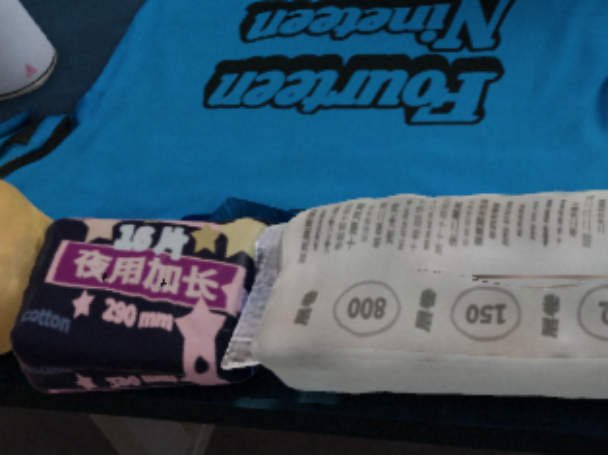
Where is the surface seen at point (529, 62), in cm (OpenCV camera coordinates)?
(15.8, -11.6, 72.1)

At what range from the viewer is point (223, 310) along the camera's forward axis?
0.586 m

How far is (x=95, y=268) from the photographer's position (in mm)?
609

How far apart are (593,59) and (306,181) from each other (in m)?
0.214

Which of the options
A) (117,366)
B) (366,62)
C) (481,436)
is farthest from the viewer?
(366,62)

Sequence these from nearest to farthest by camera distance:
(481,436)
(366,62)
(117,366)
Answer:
(481,436) < (117,366) < (366,62)

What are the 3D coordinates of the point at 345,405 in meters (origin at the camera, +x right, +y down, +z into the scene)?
(0.023, 0.098, 0.568)

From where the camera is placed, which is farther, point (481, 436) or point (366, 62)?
point (366, 62)

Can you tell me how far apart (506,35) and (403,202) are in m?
0.259

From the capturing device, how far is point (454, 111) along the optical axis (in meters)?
0.708

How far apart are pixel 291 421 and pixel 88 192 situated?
0.824ft

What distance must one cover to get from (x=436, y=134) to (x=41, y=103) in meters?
0.338

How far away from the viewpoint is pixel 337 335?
1.665 feet

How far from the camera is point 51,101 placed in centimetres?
85.2

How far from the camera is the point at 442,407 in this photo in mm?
549

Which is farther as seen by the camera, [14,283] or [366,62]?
[366,62]

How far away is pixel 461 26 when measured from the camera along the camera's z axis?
0.771 m

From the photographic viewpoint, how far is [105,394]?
2.049ft

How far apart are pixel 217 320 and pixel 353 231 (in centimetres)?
9.8

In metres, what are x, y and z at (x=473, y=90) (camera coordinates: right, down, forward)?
(0.118, -0.096, 0.717)

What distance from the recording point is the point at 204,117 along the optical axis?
0.779m

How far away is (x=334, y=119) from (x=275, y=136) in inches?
1.69
